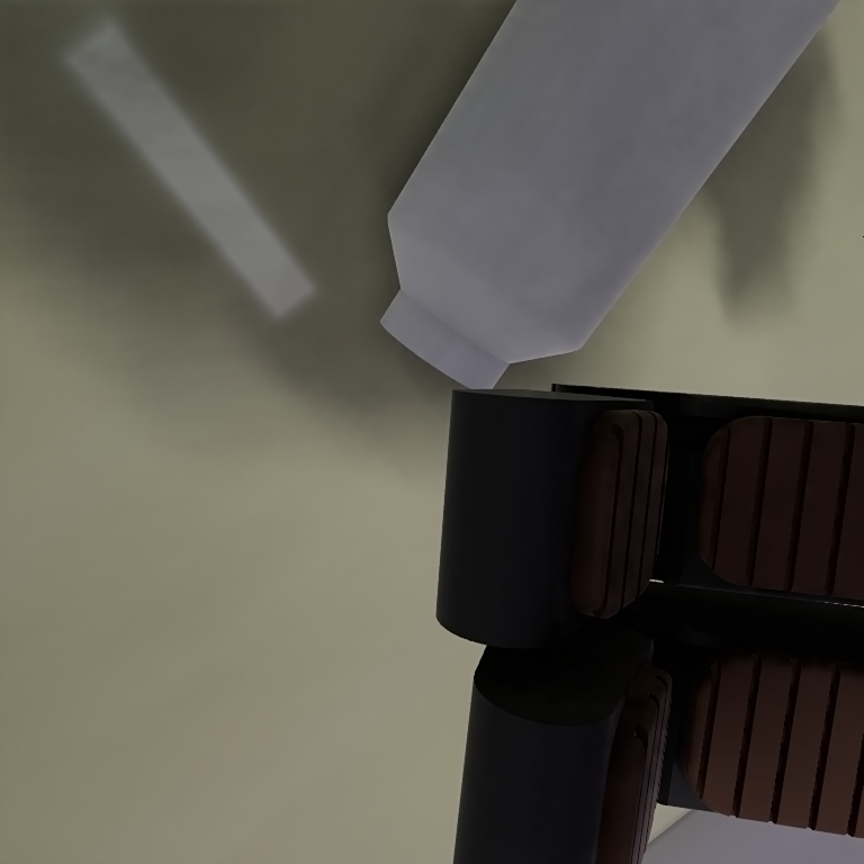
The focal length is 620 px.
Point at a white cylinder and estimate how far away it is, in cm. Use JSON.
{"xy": [644, 115], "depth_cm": 9.2}
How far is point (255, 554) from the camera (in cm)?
15.4
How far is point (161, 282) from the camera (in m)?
0.123
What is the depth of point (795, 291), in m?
0.178
